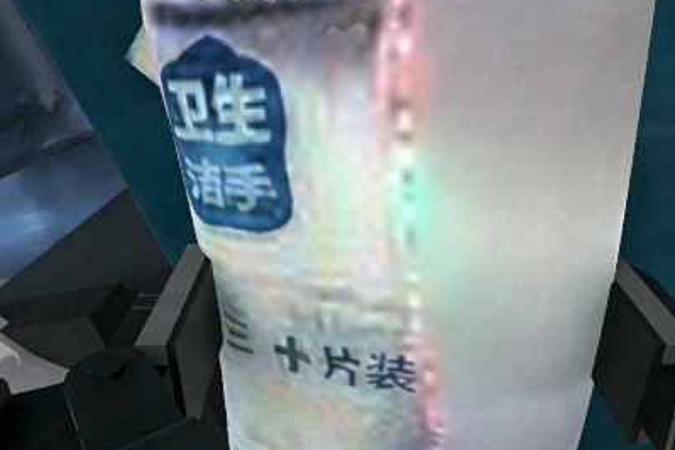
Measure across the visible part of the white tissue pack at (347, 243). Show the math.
Real size ≈ 7.9 cm
Endpoints: (200, 245), (619, 241)
Size in pixels = √((619 − 200)² + (245 − 241)²) = 419 px
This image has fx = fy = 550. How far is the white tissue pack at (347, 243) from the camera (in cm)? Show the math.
Distance from the camera = focal length × real size / size in pixels = 550 × 7.9 / 419 = 10.4 cm
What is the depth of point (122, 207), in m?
0.404
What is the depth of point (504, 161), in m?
0.087
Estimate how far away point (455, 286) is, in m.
0.096
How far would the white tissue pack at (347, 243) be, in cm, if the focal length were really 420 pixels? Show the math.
Distance from the camera = focal length × real size / size in pixels = 420 × 7.9 / 419 = 7.9 cm
